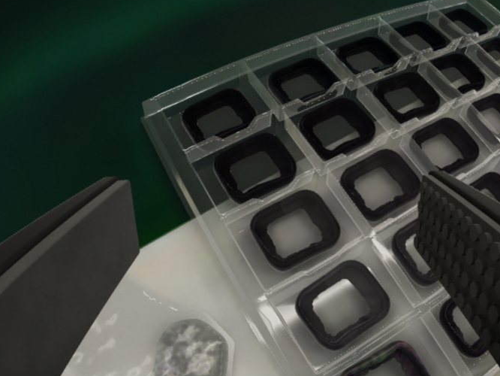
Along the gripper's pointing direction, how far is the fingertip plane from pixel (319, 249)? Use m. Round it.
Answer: around 0.13m
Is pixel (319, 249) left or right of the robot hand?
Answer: right
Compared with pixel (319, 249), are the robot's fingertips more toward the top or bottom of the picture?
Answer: top
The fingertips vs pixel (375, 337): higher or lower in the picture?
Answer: higher
